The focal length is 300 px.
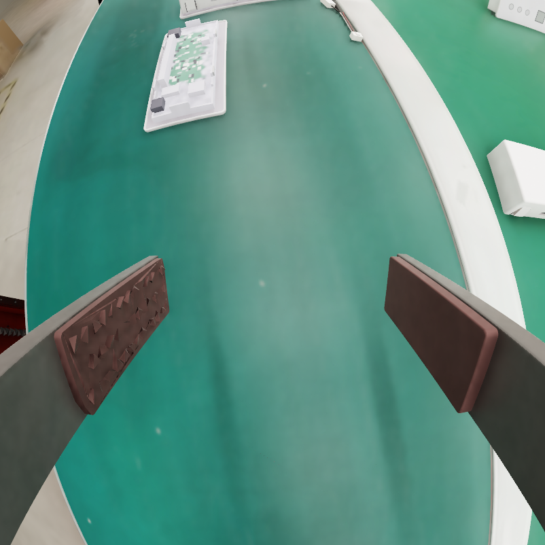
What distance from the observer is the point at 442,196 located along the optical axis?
0.16m

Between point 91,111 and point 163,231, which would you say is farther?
point 91,111

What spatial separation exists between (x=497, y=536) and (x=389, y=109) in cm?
32.2

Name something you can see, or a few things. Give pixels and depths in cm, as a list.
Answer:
- white housing (520, 188): 14.2 cm

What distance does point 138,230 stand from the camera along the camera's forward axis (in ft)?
0.57

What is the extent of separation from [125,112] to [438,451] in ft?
1.07

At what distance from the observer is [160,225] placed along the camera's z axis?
0.17 meters

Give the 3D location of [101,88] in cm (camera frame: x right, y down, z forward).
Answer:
(-16.2, -17.4, 21.3)

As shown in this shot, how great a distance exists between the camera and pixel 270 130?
0.600 ft

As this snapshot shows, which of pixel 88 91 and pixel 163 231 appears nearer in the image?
pixel 163 231

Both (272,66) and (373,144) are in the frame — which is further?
(272,66)

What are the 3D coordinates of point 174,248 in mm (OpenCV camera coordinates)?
(-58, -15, 170)

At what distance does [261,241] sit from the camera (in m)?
0.17

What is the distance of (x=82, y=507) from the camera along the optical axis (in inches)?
5.42

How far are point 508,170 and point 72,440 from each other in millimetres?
350

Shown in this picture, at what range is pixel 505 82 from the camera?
0.631 ft

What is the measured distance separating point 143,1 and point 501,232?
472 millimetres

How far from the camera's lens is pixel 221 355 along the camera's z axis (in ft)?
0.51
